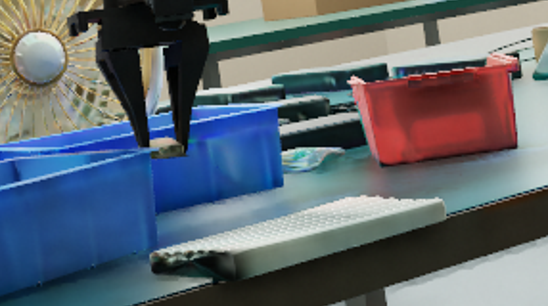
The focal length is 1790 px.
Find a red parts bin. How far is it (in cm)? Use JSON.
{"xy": [443, 132], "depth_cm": 137.8}
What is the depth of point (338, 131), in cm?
154.4
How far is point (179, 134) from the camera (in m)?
1.208
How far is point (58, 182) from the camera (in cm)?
107.2
